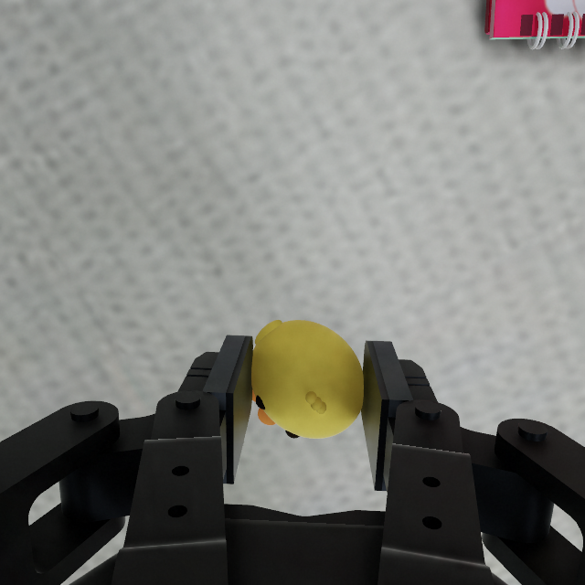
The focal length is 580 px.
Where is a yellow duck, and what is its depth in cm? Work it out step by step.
Position in the image: (317, 398)
Edges: (307, 321), (307, 437)
Size in pixels = 437 - 321 = 116 px
Actual size ≈ 3.1 cm
Depth = focal length × actual size / size in pixels = 580 × 3.1 / 116 = 15.5 cm
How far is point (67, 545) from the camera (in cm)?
10.2
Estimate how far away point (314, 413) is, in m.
0.145
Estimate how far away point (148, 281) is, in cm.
24.6
